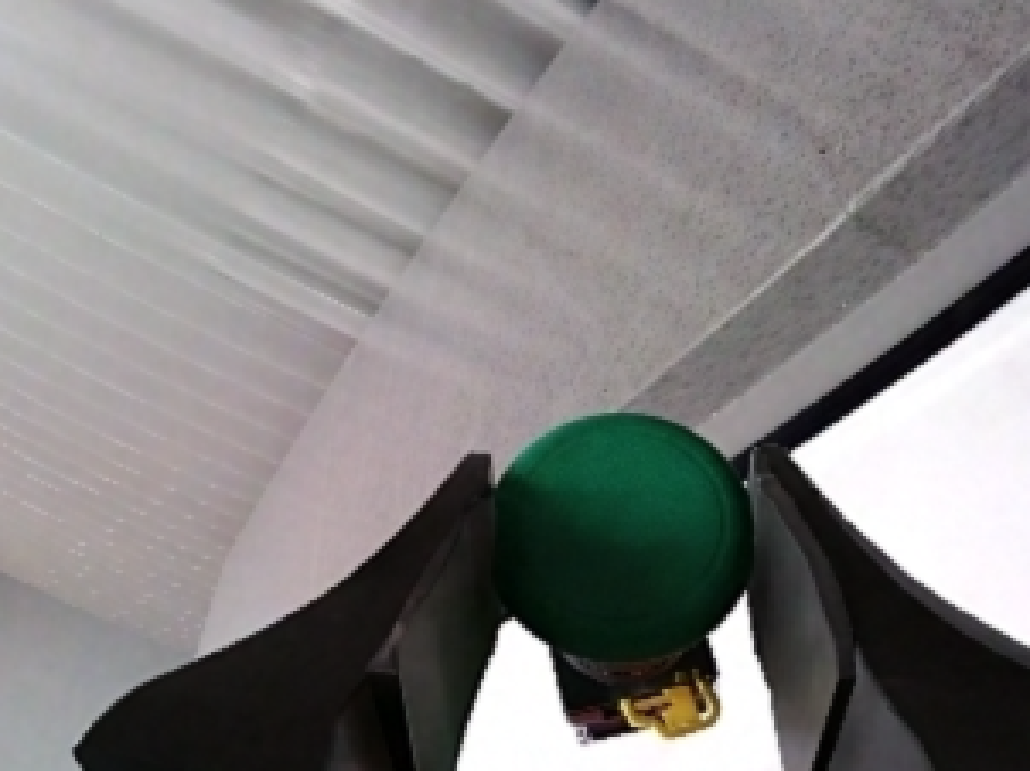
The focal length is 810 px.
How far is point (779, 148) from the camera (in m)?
0.356
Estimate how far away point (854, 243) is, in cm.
29.8
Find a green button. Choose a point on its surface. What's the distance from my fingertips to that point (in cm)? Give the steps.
Where the fingertips would meet: pixel (622, 497), depth: about 12.1 cm
Green button: pixel (574, 523), depth: about 10.5 cm
Ahead = object depth - fingertip depth = 10.5 - 12.1 = -1.6 cm
Right of the fingertips: about -0.6 cm
Down from the fingertips: about 0.0 cm
Straight-line distance = sqrt(ahead^2 + right^2 + down^2) = sqrt((-1.6)^2 + (-0.6)^2 + 0.0^2) = 1.7 cm
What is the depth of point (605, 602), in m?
0.098
